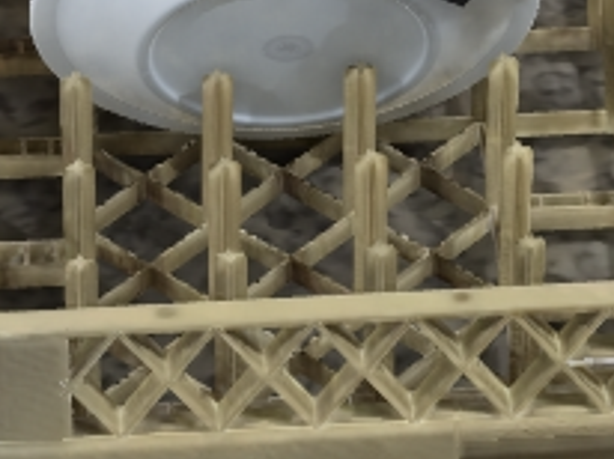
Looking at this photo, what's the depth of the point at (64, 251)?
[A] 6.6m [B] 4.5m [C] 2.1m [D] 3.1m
C
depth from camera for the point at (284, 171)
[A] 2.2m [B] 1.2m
A
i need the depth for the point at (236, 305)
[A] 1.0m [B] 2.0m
B
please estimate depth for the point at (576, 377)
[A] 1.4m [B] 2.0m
B
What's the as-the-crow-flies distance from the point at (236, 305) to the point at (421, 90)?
0.2m
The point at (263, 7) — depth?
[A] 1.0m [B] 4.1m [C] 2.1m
C
